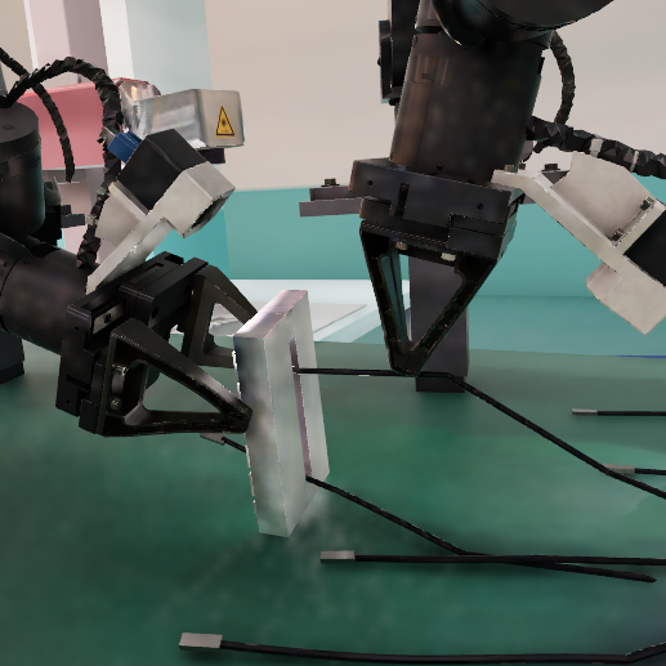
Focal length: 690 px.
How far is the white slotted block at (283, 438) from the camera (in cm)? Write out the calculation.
Physical size ≈ 12.1 cm
Endpoints: (267, 302), (294, 527)
Apparent size = √((294 - 267)² + (527 - 302)²) = 227 px
Distance from the camera = focal length × physical size / apparent size = 690 × 12.1 / 227 = 36.8 cm
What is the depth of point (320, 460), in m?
0.407
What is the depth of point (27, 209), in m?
0.366
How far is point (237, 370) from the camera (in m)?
0.336
